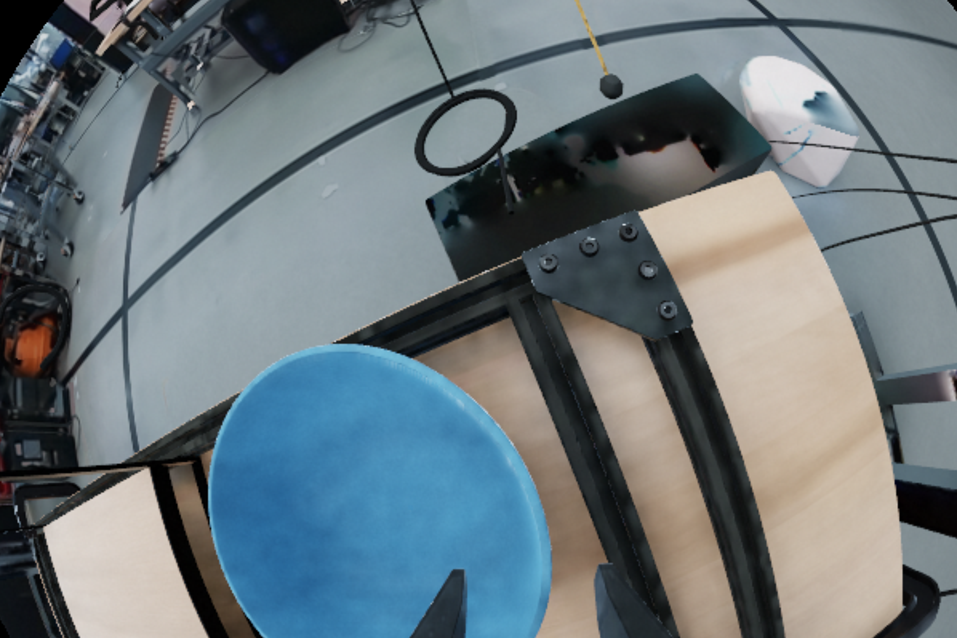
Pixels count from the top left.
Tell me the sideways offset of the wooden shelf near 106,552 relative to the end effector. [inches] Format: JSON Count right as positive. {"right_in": -13.5}
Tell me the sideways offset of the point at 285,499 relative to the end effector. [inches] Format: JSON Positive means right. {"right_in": -4.8}
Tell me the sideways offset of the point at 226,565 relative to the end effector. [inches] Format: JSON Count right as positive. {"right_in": -5.2}
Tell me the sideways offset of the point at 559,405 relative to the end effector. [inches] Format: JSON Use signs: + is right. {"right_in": 0.6}
